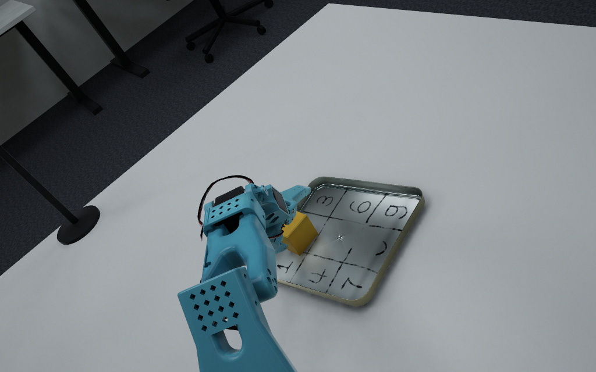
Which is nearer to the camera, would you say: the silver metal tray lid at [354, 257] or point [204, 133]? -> The silver metal tray lid at [354, 257].
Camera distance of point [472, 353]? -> About 0.491 metres.
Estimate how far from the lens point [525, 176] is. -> About 0.611 metres.
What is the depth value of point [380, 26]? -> About 1.019 metres.
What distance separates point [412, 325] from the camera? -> About 0.539 metres.
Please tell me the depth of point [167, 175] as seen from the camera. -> About 0.967 metres.
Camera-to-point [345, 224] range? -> About 0.678 metres.
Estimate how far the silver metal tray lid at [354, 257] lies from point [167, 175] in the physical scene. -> About 0.470 metres.
